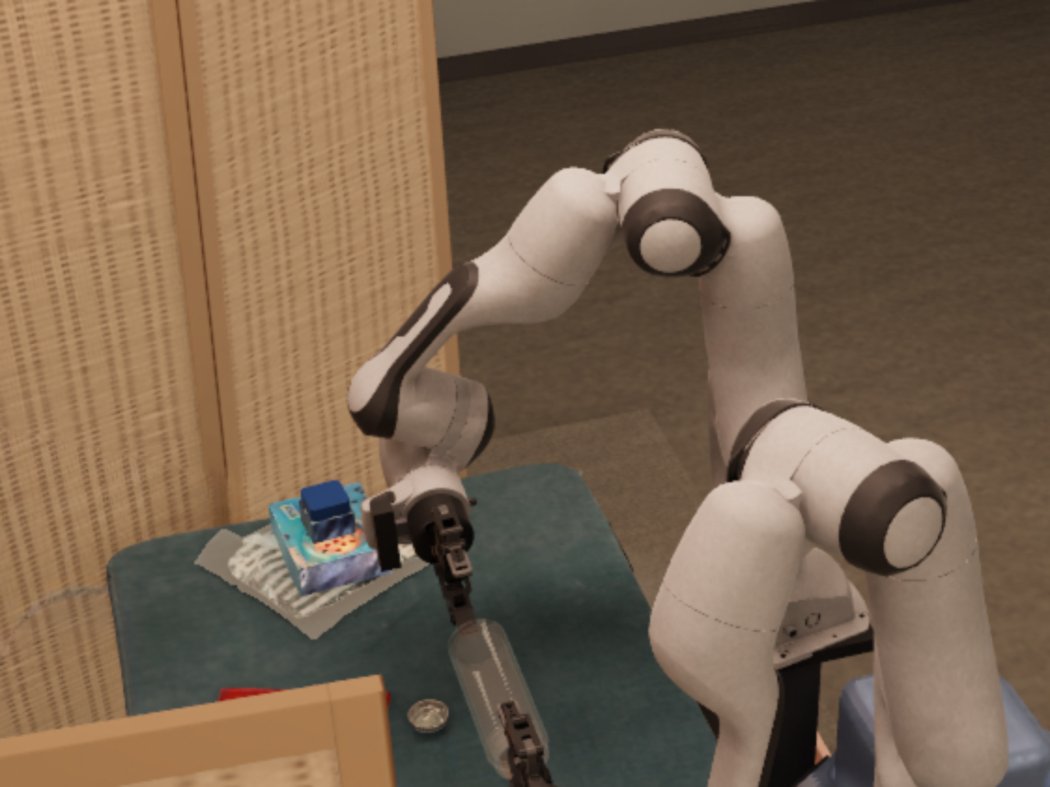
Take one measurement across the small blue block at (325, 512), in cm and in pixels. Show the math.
True size ≈ 7.9 cm
Endpoints: (318, 484), (333, 538)
Apparent size = sqrt((333 - 318)^2 + (538 - 484)^2) = 56 px
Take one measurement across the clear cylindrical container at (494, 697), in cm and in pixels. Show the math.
True size ≈ 6.6 cm
Endpoints: (469, 708), (526, 684)
Apparent size = sqrt((526 - 469)^2 + (708 - 684)^2) = 62 px
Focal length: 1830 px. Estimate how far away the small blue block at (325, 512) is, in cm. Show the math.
Depth = focal length * true size / apparent size = 1830 * 7.9 / 56 = 258.2 cm
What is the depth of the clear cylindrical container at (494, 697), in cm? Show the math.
Depth = focal length * true size / apparent size = 1830 * 6.6 / 62 = 194.8 cm
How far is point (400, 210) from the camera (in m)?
2.88
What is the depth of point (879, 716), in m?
1.91
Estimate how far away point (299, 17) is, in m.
2.57
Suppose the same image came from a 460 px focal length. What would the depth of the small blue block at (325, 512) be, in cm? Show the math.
Depth = focal length * true size / apparent size = 460 * 7.9 / 56 = 64.9 cm
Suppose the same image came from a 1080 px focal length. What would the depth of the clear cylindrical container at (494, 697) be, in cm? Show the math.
Depth = focal length * true size / apparent size = 1080 * 6.6 / 62 = 115.0 cm
